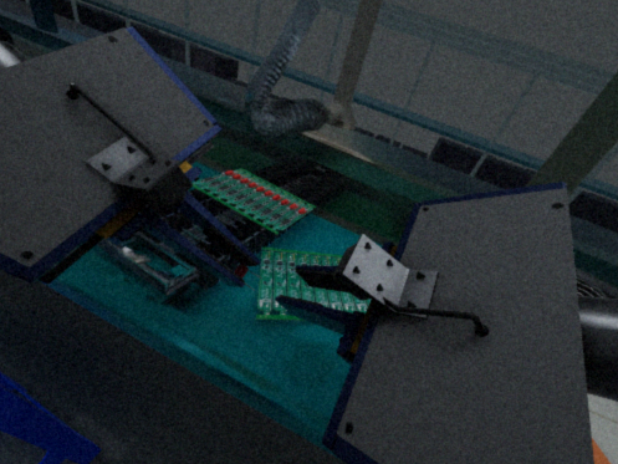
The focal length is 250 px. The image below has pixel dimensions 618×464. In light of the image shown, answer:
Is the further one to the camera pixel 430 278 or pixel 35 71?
pixel 35 71

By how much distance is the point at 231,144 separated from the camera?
66.9 cm

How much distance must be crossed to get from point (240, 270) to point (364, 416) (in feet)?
0.556

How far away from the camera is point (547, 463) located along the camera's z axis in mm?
65

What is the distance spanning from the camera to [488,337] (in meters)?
0.093

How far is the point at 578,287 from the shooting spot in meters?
0.290

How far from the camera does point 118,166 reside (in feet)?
0.546

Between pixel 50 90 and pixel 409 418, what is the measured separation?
244 mm

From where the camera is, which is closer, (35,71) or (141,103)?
(35,71)

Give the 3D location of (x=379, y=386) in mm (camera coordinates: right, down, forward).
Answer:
(32, 67, 107)

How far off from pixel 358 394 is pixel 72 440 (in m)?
0.844

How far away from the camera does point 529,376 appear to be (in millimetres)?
79

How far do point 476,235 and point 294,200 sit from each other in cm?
33.0

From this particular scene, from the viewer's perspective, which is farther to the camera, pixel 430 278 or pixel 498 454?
pixel 430 278

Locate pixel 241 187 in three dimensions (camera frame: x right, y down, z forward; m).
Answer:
(-0.106, -0.076, 0.428)

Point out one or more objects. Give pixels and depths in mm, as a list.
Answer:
- green circuit board panel (230, 183): 429 mm

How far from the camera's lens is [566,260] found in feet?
0.307

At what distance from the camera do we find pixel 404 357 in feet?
0.355
